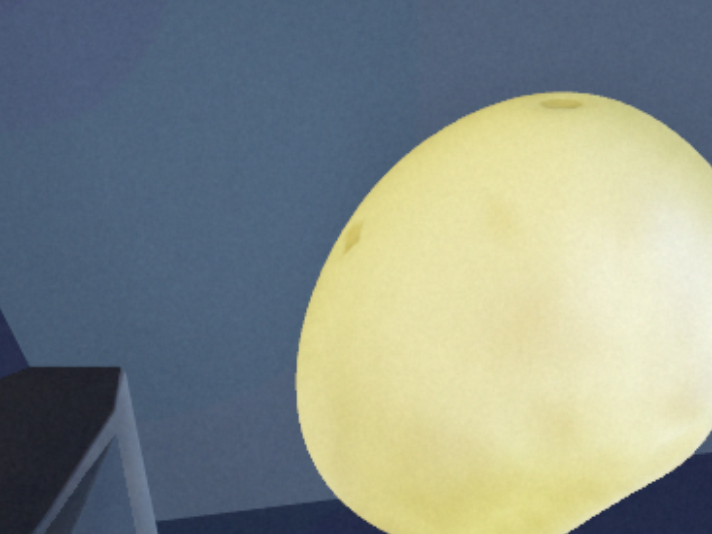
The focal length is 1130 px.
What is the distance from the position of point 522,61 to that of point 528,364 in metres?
0.035

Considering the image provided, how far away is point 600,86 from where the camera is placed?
108 millimetres

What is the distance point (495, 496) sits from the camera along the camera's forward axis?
92 millimetres

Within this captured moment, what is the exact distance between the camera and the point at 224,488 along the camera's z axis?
0.139 metres

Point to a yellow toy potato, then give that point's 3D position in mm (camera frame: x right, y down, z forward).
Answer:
(441, 356), at (7, 7, 87)

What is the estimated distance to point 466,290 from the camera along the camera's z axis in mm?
87

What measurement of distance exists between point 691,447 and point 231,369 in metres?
0.056

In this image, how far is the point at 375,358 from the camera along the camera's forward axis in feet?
0.297

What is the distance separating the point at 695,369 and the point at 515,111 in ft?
0.084

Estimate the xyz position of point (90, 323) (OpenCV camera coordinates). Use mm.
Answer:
(-29, 6, 127)

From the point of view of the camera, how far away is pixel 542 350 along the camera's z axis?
8.5cm

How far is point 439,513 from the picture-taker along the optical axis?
0.310 feet

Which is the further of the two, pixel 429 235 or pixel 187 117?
pixel 187 117

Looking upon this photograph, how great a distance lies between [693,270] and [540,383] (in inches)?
0.58

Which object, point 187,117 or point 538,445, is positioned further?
point 187,117

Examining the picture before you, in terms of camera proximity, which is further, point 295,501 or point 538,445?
point 295,501

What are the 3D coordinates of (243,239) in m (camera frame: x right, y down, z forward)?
(-0.012, -0.003, 0.120)

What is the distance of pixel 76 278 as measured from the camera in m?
0.124
